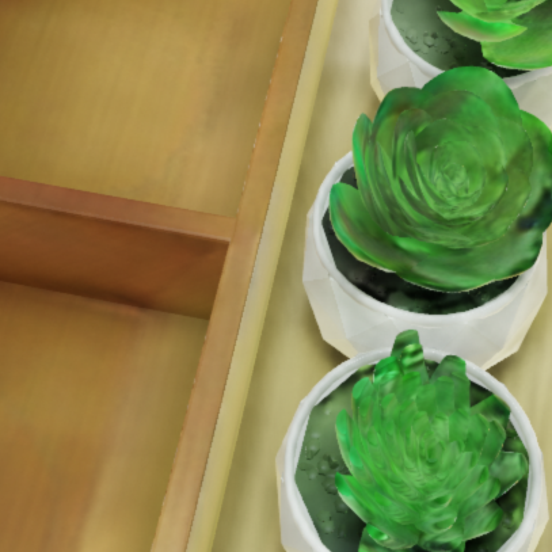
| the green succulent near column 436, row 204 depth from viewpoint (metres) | 0.26 |
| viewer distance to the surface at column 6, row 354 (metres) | 0.30 |
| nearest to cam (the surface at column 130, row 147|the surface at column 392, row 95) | surface at column 392, row 95 |
